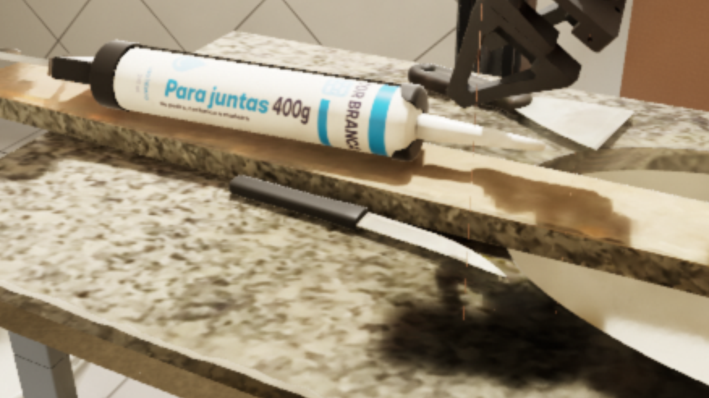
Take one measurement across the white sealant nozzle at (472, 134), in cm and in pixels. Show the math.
Physical span ≈ 8.3 cm
Edges: (417, 125), (545, 146)
Apparent span = sqrt((545 - 417)^2 + (146 - 125)^2) = 130 px
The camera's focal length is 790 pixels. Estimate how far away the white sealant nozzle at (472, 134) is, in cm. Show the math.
Depth = focal length * physical span / apparent span = 790 * 8.3 / 130 = 50.4 cm
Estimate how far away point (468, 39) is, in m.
0.43
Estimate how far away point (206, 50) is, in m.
0.79
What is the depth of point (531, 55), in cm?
42.2
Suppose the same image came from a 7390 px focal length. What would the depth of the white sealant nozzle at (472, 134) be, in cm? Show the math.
Depth = focal length * physical span / apparent span = 7390 * 8.3 / 130 = 471.8 cm
